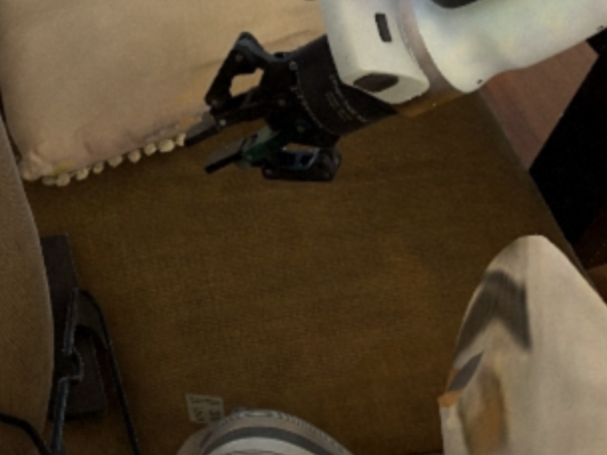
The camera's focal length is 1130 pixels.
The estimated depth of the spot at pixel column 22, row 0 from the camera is 1048 mm.
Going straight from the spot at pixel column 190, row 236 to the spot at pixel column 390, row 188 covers 221 mm.
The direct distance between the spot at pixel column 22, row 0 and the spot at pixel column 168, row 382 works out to 383 mm.
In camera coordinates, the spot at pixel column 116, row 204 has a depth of 1089 mm.
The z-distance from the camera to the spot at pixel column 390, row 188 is 1169 mm.
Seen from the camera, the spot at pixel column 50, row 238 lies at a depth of 1037 mm.
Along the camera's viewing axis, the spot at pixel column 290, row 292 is 1059 mm out.
